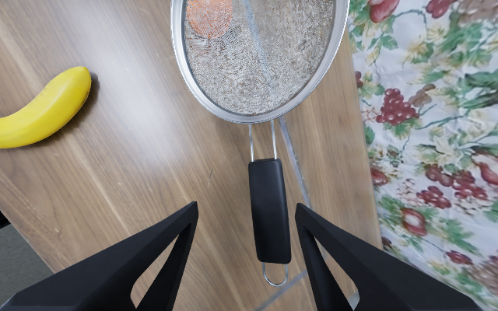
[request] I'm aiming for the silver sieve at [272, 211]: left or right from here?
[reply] Right
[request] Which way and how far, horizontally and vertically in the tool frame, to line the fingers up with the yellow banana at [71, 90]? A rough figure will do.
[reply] Left 23 cm, up 8 cm
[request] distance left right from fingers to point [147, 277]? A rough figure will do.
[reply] Left 19 cm
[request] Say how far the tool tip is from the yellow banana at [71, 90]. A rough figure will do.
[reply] 28 cm
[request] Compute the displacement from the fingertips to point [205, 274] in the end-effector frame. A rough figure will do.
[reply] Left 9 cm, down 29 cm, forward 12 cm
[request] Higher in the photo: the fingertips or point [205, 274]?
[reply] The fingertips
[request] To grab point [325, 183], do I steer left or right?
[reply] Right
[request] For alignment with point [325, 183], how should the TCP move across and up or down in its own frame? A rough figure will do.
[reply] Right 22 cm, down 16 cm
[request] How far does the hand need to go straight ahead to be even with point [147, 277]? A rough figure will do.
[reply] 9 cm
